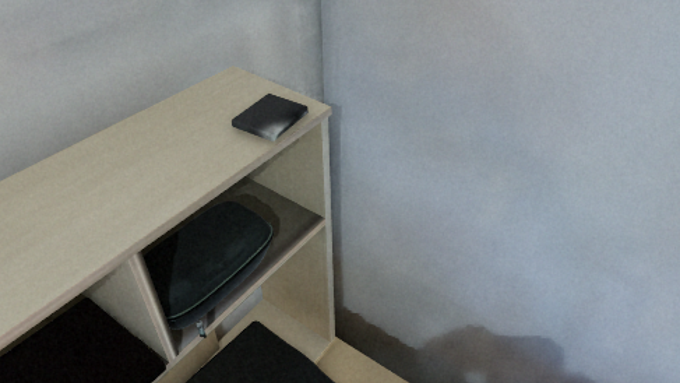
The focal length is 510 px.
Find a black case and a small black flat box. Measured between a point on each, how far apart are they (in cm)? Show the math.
Black case: pixel (212, 245), depth: about 87.4 cm
Small black flat box: pixel (274, 119), depth: about 86.8 cm
Difference across the image: about 23.9 cm
Depth difference = 87.4 - 86.8 = 0.6 cm
Straight-line distance = sqrt(difference across the image^2 + depth difference^2) = sqrt(23.9^2 + 0.6^2) = 23.9 cm
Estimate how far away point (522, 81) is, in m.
1.089
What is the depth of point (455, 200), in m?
1.370
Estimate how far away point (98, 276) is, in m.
0.629
